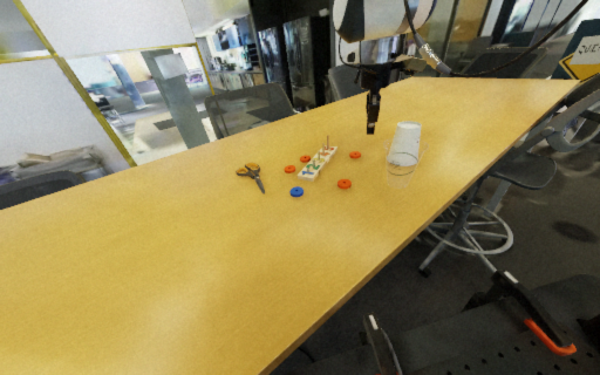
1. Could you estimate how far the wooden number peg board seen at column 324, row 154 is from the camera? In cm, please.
67.5
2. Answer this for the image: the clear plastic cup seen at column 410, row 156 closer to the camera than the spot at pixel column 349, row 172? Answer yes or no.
Yes.
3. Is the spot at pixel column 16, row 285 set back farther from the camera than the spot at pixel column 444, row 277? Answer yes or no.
No.
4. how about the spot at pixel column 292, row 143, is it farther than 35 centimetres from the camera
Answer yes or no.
Yes.
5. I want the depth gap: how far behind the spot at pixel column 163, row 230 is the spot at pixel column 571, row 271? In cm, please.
73.5
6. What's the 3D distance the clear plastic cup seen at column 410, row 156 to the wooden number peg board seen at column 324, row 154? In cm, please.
29.8
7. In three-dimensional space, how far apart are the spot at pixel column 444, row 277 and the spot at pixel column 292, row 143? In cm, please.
132.1
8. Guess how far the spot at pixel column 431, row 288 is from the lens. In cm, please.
123.0
